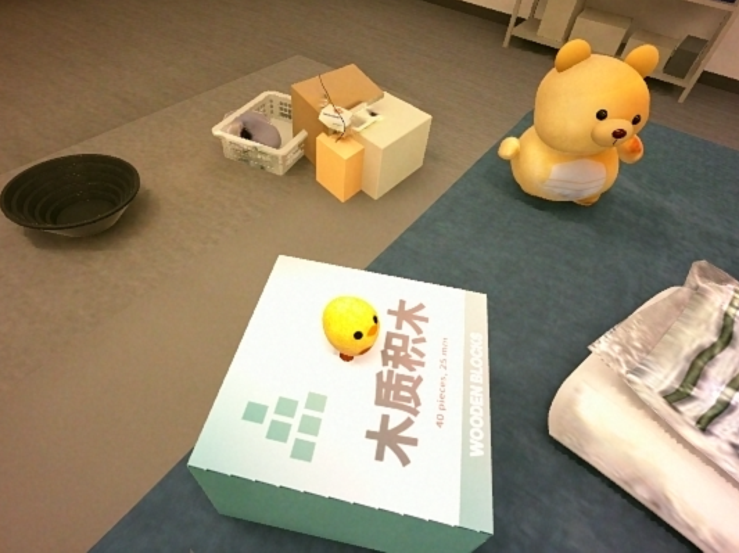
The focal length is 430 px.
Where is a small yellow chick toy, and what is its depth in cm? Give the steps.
Location: (343, 313)
Edges: (336, 298), (366, 351)
Apparent span = sqrt((366 - 336)**2 + (351 - 298)**2) = 61 px
Actual span ~ 3.8 cm
Depth = focal length * actual span / apparent span = 430 * 3.8 / 61 = 26.8 cm
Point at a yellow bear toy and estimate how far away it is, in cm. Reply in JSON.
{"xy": [595, 125], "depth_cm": 44.0}
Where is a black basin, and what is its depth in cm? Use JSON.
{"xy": [81, 186], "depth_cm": 157.1}
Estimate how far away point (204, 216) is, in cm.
159.5
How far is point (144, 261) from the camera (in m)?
1.421
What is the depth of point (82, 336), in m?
1.212
